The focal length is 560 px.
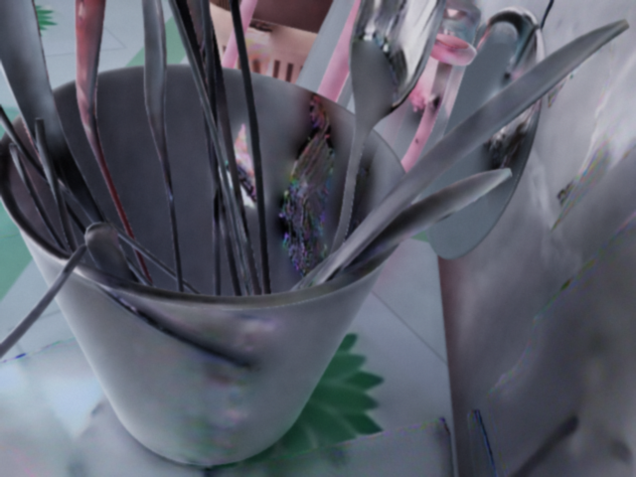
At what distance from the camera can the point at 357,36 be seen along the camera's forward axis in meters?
0.196

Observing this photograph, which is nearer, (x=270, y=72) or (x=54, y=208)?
(x=54, y=208)

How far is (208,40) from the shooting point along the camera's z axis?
161mm

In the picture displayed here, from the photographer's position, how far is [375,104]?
0.627 feet

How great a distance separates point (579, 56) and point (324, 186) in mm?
157

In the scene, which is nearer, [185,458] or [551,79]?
[551,79]

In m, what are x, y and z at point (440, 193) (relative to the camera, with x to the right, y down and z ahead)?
(0.032, -0.012, 0.148)

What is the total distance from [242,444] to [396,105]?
152mm

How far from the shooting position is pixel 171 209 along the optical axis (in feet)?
0.676

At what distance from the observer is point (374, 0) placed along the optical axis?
18.8 centimetres

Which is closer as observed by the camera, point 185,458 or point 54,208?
point 54,208

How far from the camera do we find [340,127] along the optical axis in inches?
9.75

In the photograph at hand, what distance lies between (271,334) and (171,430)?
8.1 cm

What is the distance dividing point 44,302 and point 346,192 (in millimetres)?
118

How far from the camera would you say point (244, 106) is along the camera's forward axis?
260 mm

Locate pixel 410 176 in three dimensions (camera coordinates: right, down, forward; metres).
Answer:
(0.024, -0.016, 0.146)

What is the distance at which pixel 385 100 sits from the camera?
0.612 feet
